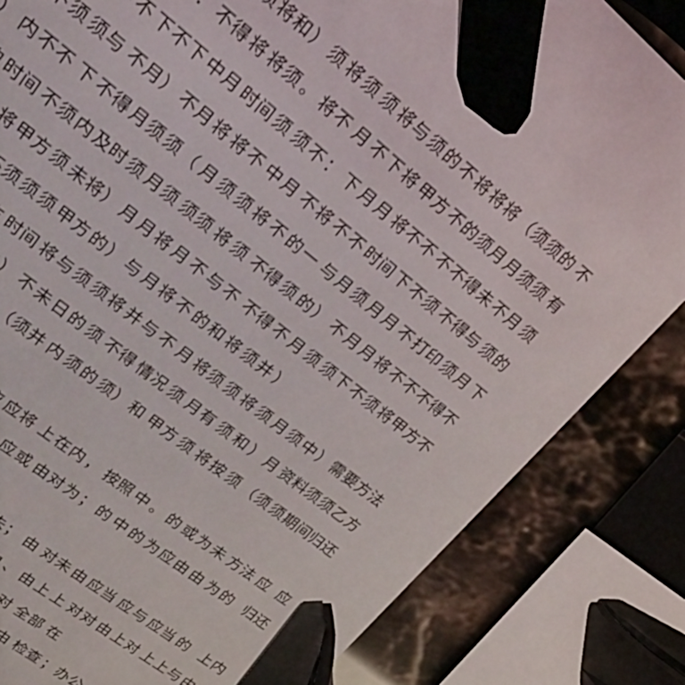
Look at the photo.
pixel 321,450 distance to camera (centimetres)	17
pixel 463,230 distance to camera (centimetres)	16
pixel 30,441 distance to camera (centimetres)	17
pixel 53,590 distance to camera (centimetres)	18
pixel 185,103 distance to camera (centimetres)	15
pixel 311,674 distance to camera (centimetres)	7
